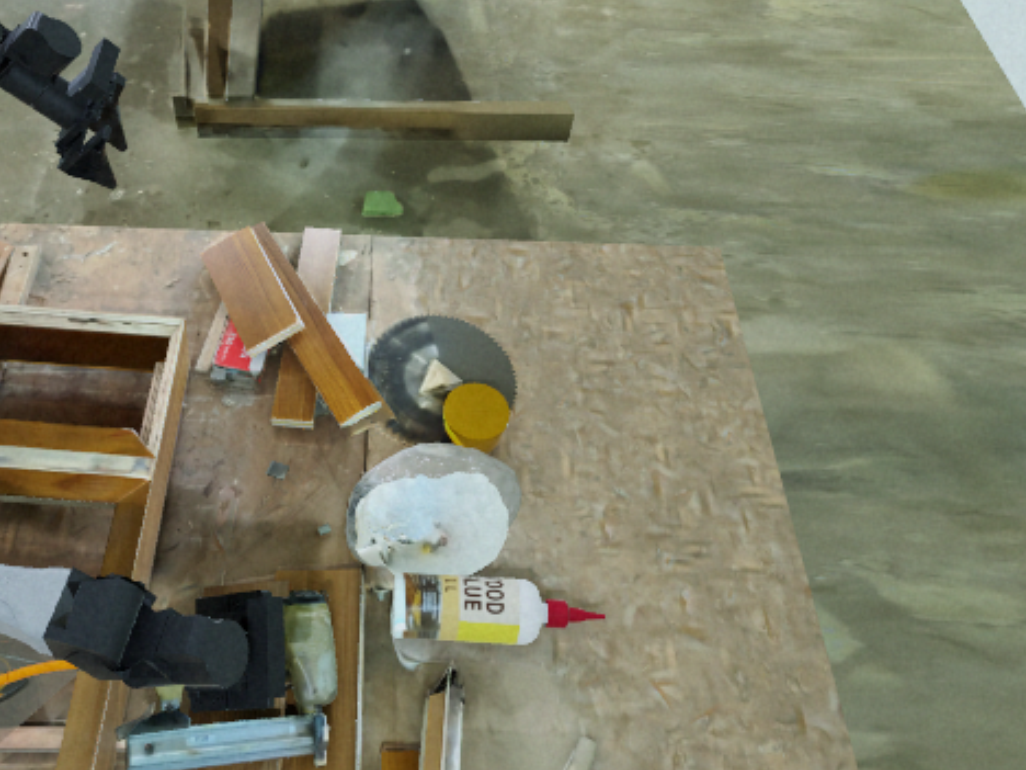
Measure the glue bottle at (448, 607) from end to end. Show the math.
Actual size ≈ 19.0 cm
Opposite edges: (392, 604), (547, 613)
Apparent size = sqrt((547 - 392)^2 + (613 - 604)^2) = 155 px
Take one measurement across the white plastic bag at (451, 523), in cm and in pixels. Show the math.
Actual size ≈ 18.2 cm
Opposite edges: (355, 523), (505, 523)
Apparent size = 505 - 355 = 150 px
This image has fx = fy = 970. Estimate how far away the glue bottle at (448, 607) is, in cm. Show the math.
Depth = focal length * actual size / apparent size = 970 * 19.0 / 155 = 118.9 cm
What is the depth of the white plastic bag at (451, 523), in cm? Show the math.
Depth = focal length * actual size / apparent size = 970 * 18.2 / 150 = 117.7 cm
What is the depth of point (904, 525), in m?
2.199
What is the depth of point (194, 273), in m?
1.557
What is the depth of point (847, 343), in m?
2.521
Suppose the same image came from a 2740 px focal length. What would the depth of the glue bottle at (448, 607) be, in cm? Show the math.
Depth = focal length * actual size / apparent size = 2740 * 19.0 / 155 = 335.9 cm
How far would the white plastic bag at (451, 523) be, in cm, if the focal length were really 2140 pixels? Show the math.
Depth = focal length * actual size / apparent size = 2140 * 18.2 / 150 = 259.7 cm
